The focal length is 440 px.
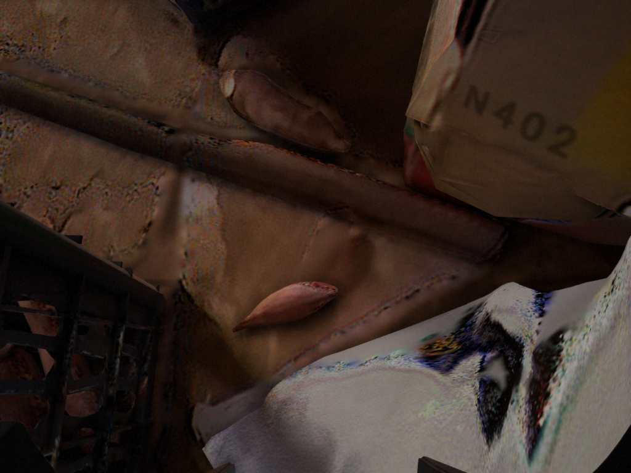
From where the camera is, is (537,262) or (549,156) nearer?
(549,156)

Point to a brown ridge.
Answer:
(254, 165)

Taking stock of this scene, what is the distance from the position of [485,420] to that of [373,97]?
1.047ft

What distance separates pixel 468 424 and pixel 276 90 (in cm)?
31.3

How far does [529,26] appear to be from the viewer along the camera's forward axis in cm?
18.0

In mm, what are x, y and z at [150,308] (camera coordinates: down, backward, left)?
(61, -368, 139)

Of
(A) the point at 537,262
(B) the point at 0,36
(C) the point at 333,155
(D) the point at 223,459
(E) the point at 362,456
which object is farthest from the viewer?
(B) the point at 0,36

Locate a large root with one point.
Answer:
(289, 124)

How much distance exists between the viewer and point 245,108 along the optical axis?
414 millimetres

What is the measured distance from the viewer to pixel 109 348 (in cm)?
30.4

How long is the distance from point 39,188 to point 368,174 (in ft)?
1.079

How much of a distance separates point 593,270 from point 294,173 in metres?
0.277

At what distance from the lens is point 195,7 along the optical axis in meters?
0.421

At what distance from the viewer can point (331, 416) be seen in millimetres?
322

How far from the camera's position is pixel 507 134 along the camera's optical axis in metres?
0.226

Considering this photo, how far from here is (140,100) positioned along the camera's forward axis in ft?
1.505

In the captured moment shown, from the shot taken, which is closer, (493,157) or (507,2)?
(507,2)

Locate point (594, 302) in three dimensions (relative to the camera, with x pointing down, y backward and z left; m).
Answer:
(0.029, -0.190, -0.121)

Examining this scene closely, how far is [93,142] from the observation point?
0.449m
